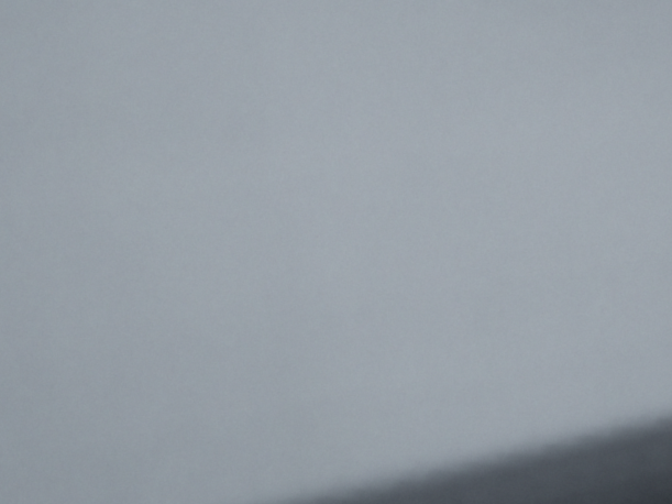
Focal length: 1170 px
<question>Does the spot at (551, 488) appear deeper in the image than the spot at (304, 130)?</question>
<answer>Yep.</answer>
<question>Does the spot at (171, 302) appear deeper in the image than the spot at (555, 440)?</question>
<answer>Nope.</answer>
<question>Does the spot at (248, 171) appear deeper in the image than the spot at (645, 502)?</question>
<answer>Nope.</answer>
<question>Estimate the camera's range to the spot at (384, 351).</question>
<answer>Roughly 161 millimeters.</answer>
<question>Length of the straight line joining the spot at (171, 302) and the spot at (248, 171)?</question>
<answer>Roughly 19 millimeters.</answer>
<question>Give me the direct distance from the spot at (645, 502) to the spot at (384, 351).</question>
<answer>Roughly 54 millimeters.</answer>
<question>Let me check the distance from the spot at (555, 440) to the spot at (304, 130).</question>
<answer>Roughly 63 millimeters.</answer>
